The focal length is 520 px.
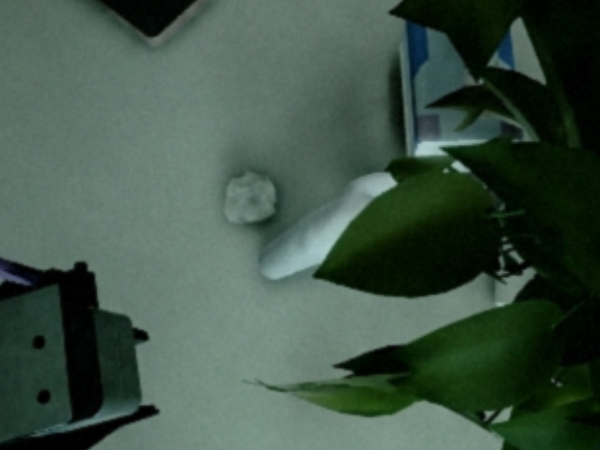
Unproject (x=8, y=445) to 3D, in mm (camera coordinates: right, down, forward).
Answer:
(-126, 99, 239)

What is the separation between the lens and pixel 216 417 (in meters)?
0.394

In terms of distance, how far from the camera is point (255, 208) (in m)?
0.434

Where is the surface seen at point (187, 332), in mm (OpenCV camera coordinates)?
(-85, 88, 418)

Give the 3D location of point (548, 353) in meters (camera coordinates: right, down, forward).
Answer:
(0.087, 0.045, 0.167)

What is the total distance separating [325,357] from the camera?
40.1cm

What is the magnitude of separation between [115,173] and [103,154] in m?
0.021

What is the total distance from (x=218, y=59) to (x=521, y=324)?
408 mm

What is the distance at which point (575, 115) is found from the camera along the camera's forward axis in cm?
21.7

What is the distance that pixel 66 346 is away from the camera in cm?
20.0

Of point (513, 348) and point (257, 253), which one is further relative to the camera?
point (257, 253)

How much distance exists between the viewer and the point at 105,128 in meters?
0.485

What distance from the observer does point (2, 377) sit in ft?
0.660

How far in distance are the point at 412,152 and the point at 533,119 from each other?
0.161 m

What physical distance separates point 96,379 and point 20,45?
42.6 cm

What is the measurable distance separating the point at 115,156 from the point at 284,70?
16.5 centimetres

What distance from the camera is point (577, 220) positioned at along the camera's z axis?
16.5 cm

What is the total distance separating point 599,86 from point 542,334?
106 millimetres

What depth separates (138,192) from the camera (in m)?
0.462
